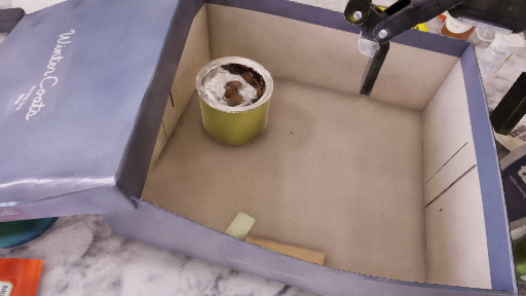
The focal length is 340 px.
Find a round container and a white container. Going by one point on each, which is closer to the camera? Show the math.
Round container: at (215, 121), depth ≈ 37.5 cm
White container: at (497, 59), depth ≈ 44.5 cm
Comparison: 37.5 < 44.5
Closer: round container
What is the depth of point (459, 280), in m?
0.276
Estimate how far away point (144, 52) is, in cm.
30.0
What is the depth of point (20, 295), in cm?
28.9
